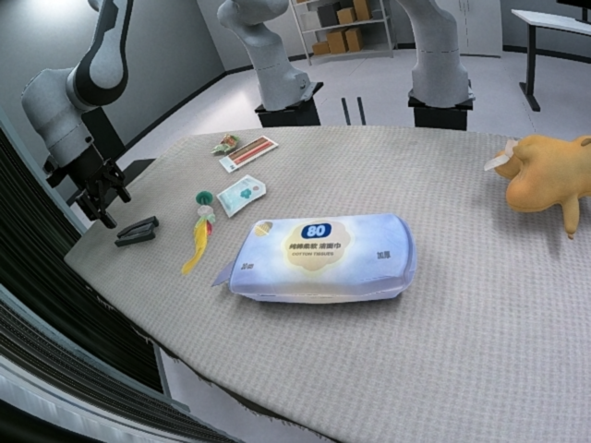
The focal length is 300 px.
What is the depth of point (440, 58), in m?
0.562
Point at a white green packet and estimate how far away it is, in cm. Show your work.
Pixel: (247, 187)
Endpoints: (222, 206), (260, 181)
Apparent size = √((260 - 222)² + (206 - 181)²) = 45 px
Real size ≈ 9.3 cm
Depth = focal length × real size / apparent size = 300 × 9.3 / 45 = 62.0 cm
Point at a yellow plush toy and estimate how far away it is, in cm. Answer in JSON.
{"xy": [568, 180], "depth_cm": 26.1}
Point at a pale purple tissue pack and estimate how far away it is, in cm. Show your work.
Pixel: (267, 249)
Endpoints: (311, 217), (315, 303)
Apparent size = √((315 - 311)² + (303 - 217)²) = 86 px
Real size ≈ 11.0 cm
Depth = focal length × real size / apparent size = 300 × 11.0 / 86 = 38.4 cm
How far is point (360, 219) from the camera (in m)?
0.353
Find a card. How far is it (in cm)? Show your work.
Pixel: (241, 158)
Endpoints: (223, 167), (270, 140)
Apparent size = √((270 - 223)² + (167 - 140)²) = 54 px
Real size ≈ 13.9 cm
Depth = focal length × real size / apparent size = 300 × 13.9 / 54 = 77.2 cm
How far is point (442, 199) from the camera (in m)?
0.436
